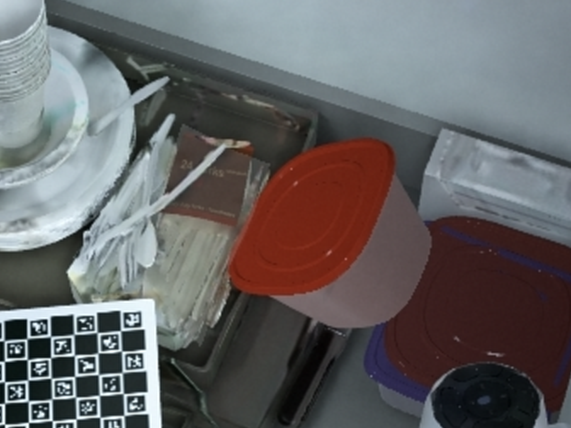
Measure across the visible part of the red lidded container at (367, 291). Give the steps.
Actual size ≈ 12.5 cm
Opposite edges: (317, 320), (421, 218)
Size in the image = √((421 − 317)² + (320 − 218)²) = 146 px
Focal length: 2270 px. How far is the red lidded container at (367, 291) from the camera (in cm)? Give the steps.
Distance = focal length × actual size ÷ size in the image = 2270 × 12.5 ÷ 146 = 194.3 cm
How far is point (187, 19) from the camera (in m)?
2.07
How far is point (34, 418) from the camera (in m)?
1.91
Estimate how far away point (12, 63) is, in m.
1.93
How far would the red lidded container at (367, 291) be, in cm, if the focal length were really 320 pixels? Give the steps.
Distance = focal length × actual size ÷ size in the image = 320 × 12.5 ÷ 146 = 27.4 cm
